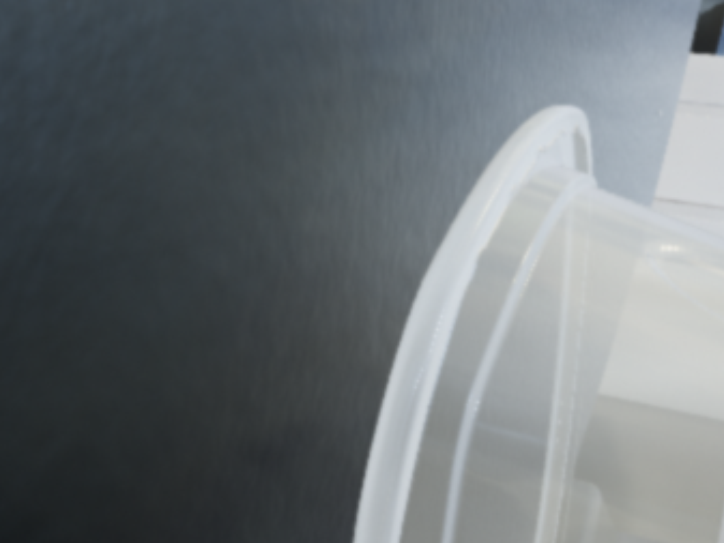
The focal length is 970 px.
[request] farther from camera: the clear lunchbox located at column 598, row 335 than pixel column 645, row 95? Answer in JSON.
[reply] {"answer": false}
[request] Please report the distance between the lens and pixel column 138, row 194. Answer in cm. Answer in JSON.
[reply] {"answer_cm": 8.8}
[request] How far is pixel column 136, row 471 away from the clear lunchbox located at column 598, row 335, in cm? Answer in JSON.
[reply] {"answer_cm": 8.5}
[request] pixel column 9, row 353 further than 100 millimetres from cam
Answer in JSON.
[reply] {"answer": false}
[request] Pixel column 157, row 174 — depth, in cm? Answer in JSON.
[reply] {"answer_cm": 9.1}
